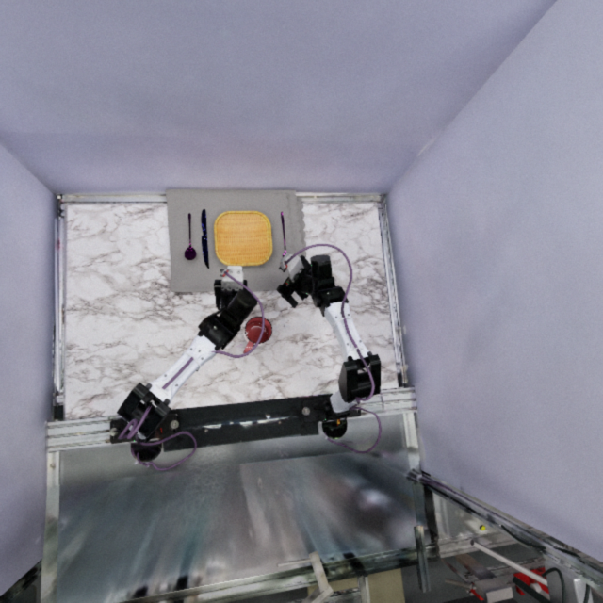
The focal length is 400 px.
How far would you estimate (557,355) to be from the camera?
0.81m

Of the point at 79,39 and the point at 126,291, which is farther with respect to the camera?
the point at 126,291

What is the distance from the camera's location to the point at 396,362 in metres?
1.47

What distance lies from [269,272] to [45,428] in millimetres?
851

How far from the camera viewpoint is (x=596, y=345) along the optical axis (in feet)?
2.37

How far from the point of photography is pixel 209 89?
921 mm

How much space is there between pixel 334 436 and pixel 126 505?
2.248ft

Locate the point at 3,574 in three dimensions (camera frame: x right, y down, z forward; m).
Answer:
(-0.732, 0.670, 0.981)

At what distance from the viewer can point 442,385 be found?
1.26 m

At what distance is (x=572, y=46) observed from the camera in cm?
72.3

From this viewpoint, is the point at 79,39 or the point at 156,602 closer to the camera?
the point at 79,39

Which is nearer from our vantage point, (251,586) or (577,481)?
(577,481)

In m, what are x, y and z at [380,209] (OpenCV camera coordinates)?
(0.310, -0.362, 1.574)

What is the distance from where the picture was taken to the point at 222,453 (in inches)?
51.10

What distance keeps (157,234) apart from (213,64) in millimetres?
675

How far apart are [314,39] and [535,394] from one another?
88.1 cm

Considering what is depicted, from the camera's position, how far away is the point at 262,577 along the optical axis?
125.8 cm
